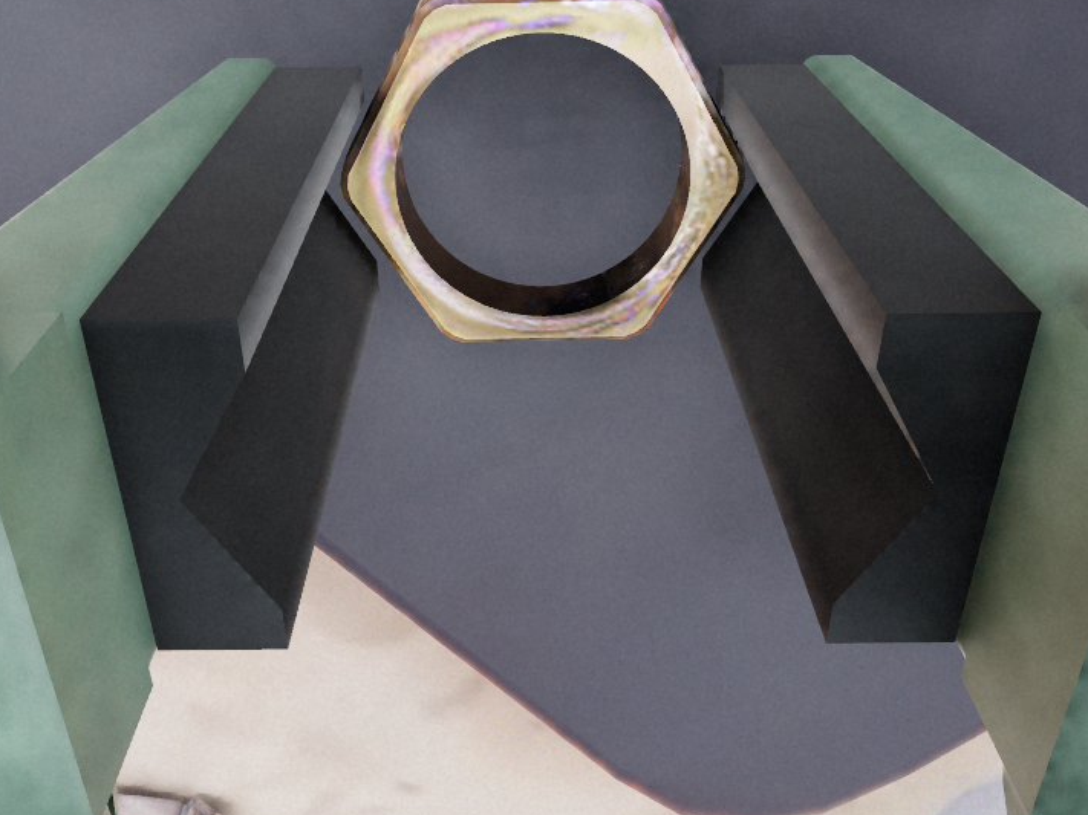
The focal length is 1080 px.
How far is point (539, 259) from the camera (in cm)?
13.7
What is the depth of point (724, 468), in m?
0.154
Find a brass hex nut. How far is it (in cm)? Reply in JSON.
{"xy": [566, 312], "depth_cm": 10.1}
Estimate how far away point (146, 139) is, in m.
0.073
